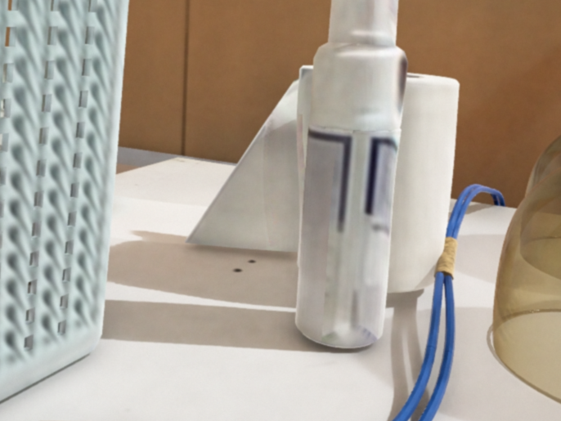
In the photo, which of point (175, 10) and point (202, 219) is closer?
point (202, 219)

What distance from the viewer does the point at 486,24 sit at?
91.0 centimetres

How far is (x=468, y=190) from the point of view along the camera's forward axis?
397 millimetres

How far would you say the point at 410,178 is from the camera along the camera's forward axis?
276 millimetres

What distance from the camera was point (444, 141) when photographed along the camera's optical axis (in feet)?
0.941

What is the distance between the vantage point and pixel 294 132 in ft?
1.127

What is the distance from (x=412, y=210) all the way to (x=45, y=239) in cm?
14.9

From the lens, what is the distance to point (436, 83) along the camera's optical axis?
0.279 meters

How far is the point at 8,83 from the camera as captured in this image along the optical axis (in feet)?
0.562

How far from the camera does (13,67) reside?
172mm

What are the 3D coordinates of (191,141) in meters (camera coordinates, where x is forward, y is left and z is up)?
(1.122, 0.151, 0.118)

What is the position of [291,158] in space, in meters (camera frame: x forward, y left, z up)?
(0.343, -0.006, 0.027)

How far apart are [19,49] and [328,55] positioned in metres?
0.103

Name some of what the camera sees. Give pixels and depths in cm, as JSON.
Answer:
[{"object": "blue cable", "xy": [446, 269], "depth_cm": 28.6}, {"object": "cylindrical container", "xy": [347, 270], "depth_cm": 24.0}]

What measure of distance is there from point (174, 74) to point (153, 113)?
80 millimetres

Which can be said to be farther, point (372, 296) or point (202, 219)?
point (202, 219)

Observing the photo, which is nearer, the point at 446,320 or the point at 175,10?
the point at 446,320

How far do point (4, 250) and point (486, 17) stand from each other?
85.3 centimetres
